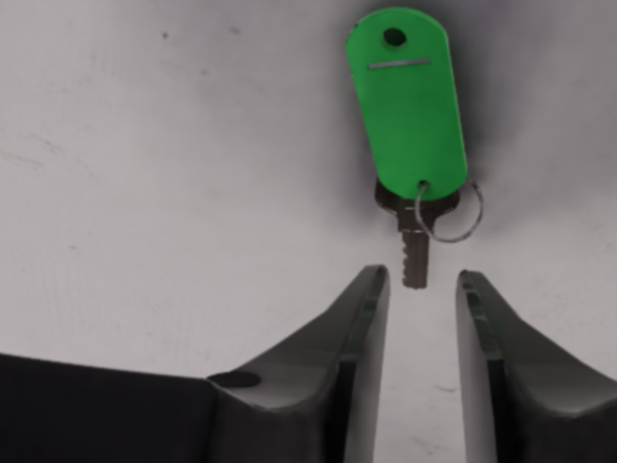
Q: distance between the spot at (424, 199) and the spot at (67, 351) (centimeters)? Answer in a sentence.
distance from the spot at (424, 199) to the spot at (67, 351) is roughly 17.7 cm
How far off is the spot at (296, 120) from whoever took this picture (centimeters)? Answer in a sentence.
The camera sees the spot at (296, 120) at a depth of 13.7 cm.
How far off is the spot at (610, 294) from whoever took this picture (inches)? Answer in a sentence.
The camera is separated from the spot at (610, 294) by 6.5 in.
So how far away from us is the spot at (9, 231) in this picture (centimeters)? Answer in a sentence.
The distance between the lens and the spot at (9, 231) is 18.4 cm.
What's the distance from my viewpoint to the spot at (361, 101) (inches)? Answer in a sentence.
Relative to the camera, the spot at (361, 101) sits at a depth of 4.9 in.
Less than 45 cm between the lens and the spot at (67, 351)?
yep
